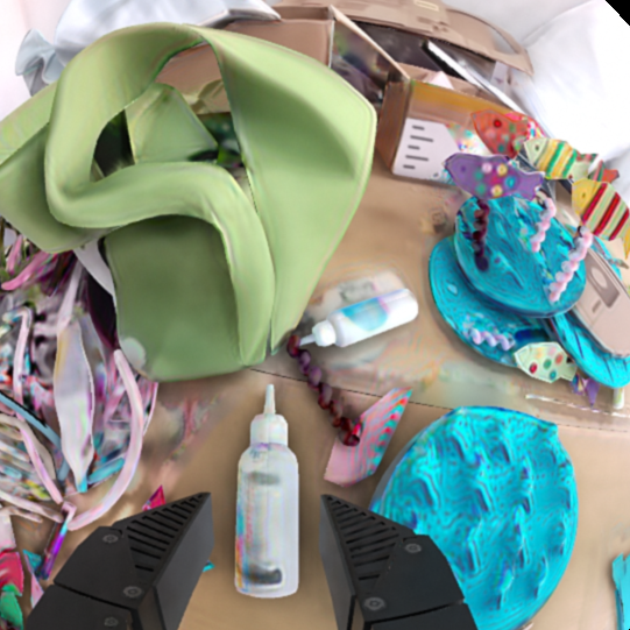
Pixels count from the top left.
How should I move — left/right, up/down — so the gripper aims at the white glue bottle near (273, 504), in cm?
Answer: Right 0.3 cm; up 0.3 cm
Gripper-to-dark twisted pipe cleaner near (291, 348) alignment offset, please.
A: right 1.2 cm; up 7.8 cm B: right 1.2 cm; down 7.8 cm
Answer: A
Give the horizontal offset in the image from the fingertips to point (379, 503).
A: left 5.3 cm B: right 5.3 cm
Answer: B
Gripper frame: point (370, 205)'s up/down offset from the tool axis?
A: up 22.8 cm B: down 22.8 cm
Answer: A
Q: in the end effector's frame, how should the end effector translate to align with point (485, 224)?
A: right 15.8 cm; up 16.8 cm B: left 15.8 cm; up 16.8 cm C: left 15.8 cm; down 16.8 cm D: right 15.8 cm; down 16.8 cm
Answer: A
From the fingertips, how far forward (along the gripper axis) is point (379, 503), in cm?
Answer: 1.2 cm
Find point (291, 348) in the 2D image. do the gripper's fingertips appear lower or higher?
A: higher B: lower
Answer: B
